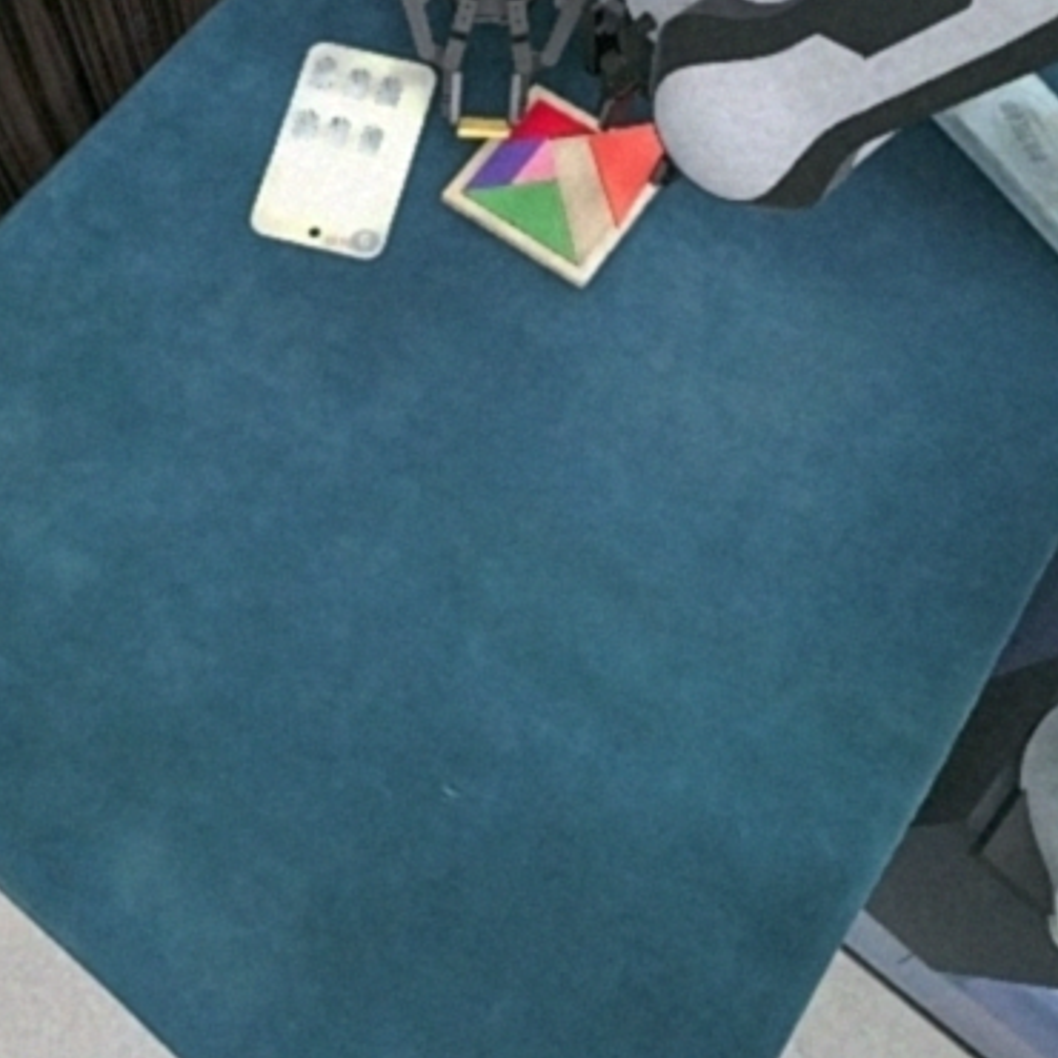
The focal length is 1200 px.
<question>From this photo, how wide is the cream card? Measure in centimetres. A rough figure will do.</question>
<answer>~10 cm</answer>
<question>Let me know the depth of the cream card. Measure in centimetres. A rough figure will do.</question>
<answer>~89 cm</answer>
